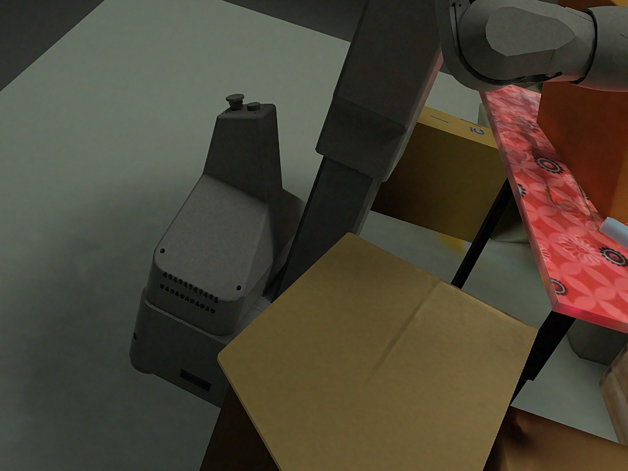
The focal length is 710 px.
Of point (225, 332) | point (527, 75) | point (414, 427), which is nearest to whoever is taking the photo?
point (527, 75)

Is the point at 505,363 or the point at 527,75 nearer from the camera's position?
the point at 527,75

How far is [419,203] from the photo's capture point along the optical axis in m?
2.586

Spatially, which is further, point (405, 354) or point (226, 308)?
point (226, 308)

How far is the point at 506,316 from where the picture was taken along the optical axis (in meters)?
1.212

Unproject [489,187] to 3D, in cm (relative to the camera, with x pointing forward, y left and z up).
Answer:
(252.6, -62.2, 16.9)

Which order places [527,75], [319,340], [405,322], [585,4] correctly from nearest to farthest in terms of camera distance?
[527,75] < [319,340] < [405,322] < [585,4]

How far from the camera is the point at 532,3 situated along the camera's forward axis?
2.817 feet

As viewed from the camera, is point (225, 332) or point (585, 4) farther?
point (225, 332)

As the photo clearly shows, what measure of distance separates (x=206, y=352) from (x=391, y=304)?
536 millimetres

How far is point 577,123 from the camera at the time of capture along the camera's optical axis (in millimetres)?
1425

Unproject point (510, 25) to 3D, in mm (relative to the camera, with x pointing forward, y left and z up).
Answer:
(841, -233, 249)

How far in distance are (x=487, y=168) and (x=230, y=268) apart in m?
1.306

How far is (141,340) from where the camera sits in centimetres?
158.3

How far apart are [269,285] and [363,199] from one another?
1.254 feet

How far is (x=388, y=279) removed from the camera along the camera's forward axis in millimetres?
1210

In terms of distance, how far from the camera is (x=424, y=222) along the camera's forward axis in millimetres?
2627

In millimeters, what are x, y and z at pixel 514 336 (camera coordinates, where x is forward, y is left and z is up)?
(1172, -330, -167)

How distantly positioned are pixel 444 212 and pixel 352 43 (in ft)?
4.612

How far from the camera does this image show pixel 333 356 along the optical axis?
102.7 cm

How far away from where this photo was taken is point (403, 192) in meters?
2.570

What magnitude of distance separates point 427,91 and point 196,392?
82.8 cm

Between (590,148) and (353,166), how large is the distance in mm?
458
